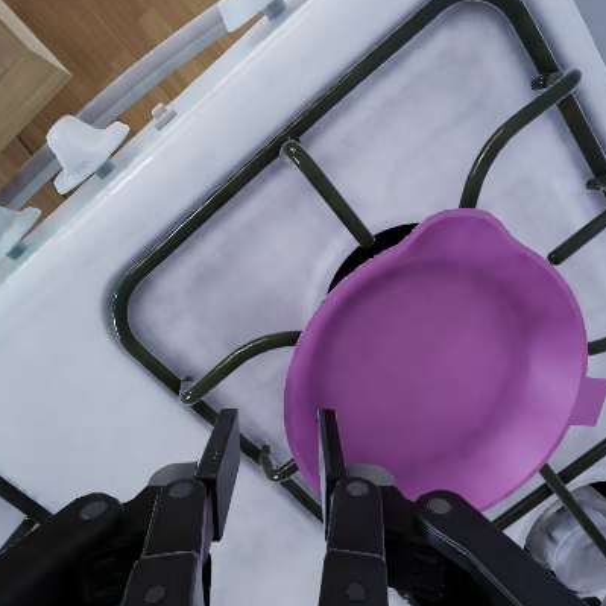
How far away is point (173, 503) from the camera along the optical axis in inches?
3.63

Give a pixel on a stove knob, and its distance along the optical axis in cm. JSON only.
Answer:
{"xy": [81, 161], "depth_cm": 20.3}

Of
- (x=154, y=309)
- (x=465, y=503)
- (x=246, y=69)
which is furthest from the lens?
(x=154, y=309)

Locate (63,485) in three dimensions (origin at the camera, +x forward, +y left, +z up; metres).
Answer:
(0.207, 0.126, -0.095)

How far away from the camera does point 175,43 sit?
292mm

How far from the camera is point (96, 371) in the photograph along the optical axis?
19.3cm

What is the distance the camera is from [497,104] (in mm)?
203

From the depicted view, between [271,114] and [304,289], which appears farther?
[304,289]

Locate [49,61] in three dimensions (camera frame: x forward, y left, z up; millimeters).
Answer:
(214, 137, 130)

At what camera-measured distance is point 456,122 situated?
0.205 metres

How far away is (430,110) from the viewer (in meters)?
0.202

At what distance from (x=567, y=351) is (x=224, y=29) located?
1.031ft

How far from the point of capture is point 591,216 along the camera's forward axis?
0.215 meters

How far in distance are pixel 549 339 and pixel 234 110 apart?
167mm

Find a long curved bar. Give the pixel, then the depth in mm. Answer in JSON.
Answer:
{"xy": [113, 108], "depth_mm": 301}

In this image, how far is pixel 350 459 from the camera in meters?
0.180

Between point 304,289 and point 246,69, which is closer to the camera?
point 246,69

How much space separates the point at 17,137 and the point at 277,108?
3.553 feet

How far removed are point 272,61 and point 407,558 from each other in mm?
181
